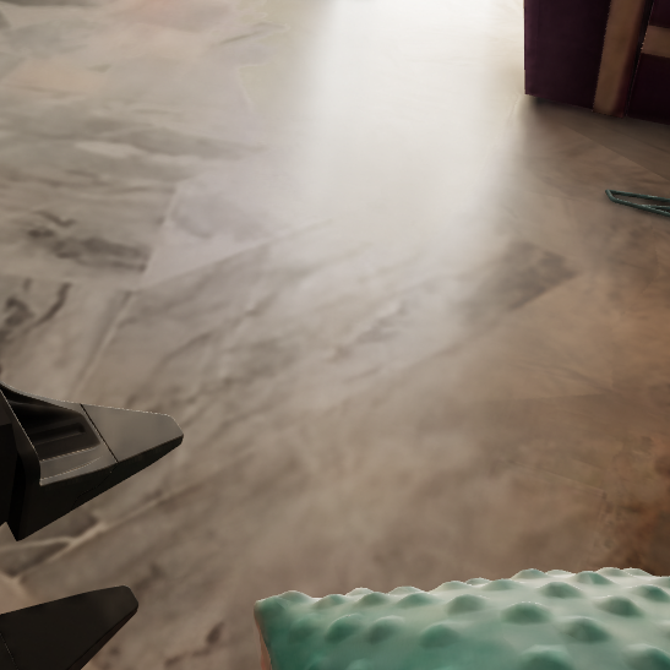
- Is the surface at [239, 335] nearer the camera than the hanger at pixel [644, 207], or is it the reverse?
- The surface at [239, 335].
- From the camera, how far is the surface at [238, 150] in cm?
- 173 centimeters.
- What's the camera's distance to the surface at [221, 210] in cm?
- 155 centimeters.
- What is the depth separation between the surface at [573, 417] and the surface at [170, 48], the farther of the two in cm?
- 92 centimeters.
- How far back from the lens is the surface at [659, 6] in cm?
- 193 centimeters.
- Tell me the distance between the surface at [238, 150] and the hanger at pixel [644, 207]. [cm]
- 65 centimeters.
